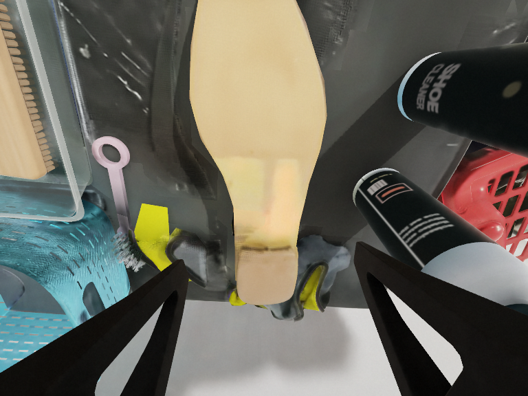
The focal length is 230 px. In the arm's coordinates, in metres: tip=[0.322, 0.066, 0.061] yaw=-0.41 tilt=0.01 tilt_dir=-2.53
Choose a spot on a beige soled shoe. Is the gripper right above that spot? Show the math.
Beige soled shoe: at (256, 137)
Going straight down, the gripper lands at: (266, 196)
Error right in the picture ≈ -0.004 m
Error up in the picture ≈ 0.046 m
Picture right, in the arm's axes = (cos(yaw), sin(yaw)) = (cos(-0.41), sin(-0.41)) = (0.917, -0.399)
Picture up, in the arm's axes = (-sin(yaw), cos(yaw)) = (0.399, 0.917)
Move = error right · picture right + error up · picture up = -0.004 · (0.917, -0.399) + 0.046 · (0.399, 0.917) = (0.015, 0.044) m
New position = tip + move = (0.322, 0.066) + (0.015, 0.044) = (0.337, 0.110) m
Length of the move = √(0.015² + 0.044²) = 0.046 m
Lined up (within 0.02 m)? 0.046 ≥ 0.02, so no
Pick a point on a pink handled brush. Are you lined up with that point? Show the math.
Pink handled brush: at (120, 146)
Going straight down, the gripper lands at: (266, 196)
Error right in the picture ≈ -0.126 m
Error up in the picture ≈ 0.039 m
Picture right, in the arm's axes = (cos(yaw), sin(yaw)) = (cos(-0.41), sin(-0.41)) = (0.917, -0.399)
Picture up, in the arm's axes = (-sin(yaw), cos(yaw)) = (0.399, 0.917)
Move = error right · picture right + error up · picture up = -0.126 · (0.917, -0.399) + 0.039 · (0.399, 0.917) = (-0.100, 0.086) m
New position = tip + move = (0.322, 0.066) + (-0.100, 0.086) = (0.222, 0.152) m
Length of the move = √((-0.100)² + 0.086²) = 0.132 m
Lined up (within 0.02 m)? 0.132 ≥ 0.02, so no
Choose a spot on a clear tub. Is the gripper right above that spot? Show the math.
Clear tub: at (47, 38)
Going straight down, the gripper lands at: (266, 196)
Error right in the picture ≈ -0.133 m
Error up in the picture ≈ 0.116 m
Picture right, in the arm's axes = (cos(yaw), sin(yaw)) = (cos(-0.41), sin(-0.41)) = (0.917, -0.399)
Picture up, in the arm's axes = (-sin(yaw), cos(yaw)) = (0.399, 0.917)
Move = error right · picture right + error up · picture up = -0.133 · (0.917, -0.399) + 0.116 · (0.399, 0.917) = (-0.076, 0.159) m
New position = tip + move = (0.322, 0.066) + (-0.076, 0.159) = (0.246, 0.225) m
Length of the move = √((-0.076)² + 0.159²) = 0.176 m
Lined up (within 0.02 m)? 0.176 ≥ 0.02, so no
